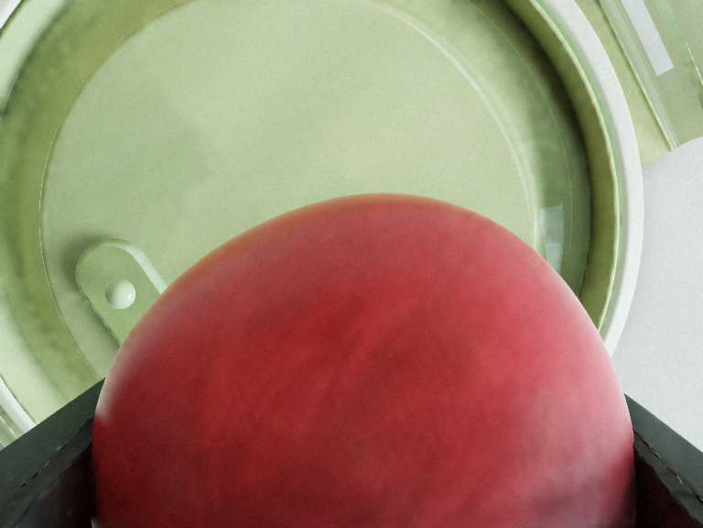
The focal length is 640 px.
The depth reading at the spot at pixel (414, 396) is 6.0 centimetres.
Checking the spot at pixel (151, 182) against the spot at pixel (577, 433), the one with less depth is the spot at pixel (577, 433).
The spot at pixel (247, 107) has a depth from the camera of 13.9 centimetres.
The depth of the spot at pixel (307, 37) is 13.6 centimetres.
